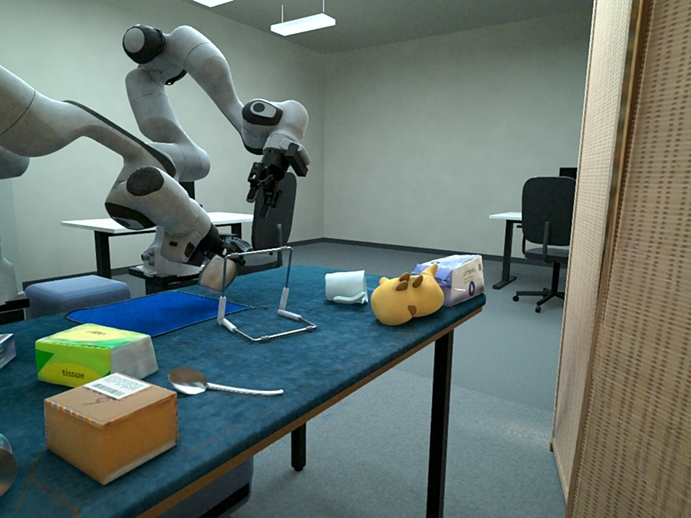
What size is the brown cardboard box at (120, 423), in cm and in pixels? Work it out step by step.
True size: about 14.1 cm
Edges: (51, 450), (176, 403)
Apparent size = sqrt((176 - 51)^2 + (450 - 403)^2) = 134 px
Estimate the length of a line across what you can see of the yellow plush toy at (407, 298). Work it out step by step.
True size: about 9.1 cm
Edges: (401, 275), (413, 316)
Apparent size = sqrt((413 - 401)^2 + (316 - 275)^2) = 43 px
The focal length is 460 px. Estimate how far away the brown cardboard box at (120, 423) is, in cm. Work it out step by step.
Depth = focal length * true size / apparent size = 460 * 14.1 / 134 = 48.4 cm
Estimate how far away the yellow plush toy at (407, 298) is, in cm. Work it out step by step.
Depth = focal length * true size / apparent size = 460 * 9.1 / 43 = 97.3 cm
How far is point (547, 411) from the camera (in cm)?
218.9
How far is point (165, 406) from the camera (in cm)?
51.8
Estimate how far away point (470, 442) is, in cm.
191.7
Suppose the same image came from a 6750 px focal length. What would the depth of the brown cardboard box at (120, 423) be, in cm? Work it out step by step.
Depth = focal length * true size / apparent size = 6750 * 14.1 / 134 = 710.3 cm
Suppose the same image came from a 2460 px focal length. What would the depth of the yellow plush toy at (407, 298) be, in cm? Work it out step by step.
Depth = focal length * true size / apparent size = 2460 * 9.1 / 43 = 520.6 cm
